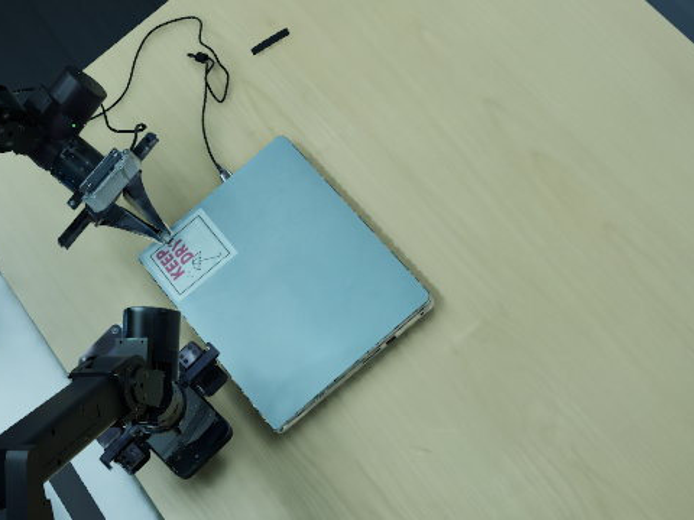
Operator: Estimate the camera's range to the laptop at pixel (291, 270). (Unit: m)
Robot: ~2.33 m.
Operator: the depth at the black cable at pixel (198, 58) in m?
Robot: ~2.56 m.
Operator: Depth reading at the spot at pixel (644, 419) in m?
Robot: ~2.09 m.
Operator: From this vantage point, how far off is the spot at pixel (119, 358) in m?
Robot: ~2.02 m.
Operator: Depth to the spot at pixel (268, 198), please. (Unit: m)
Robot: ~2.39 m.
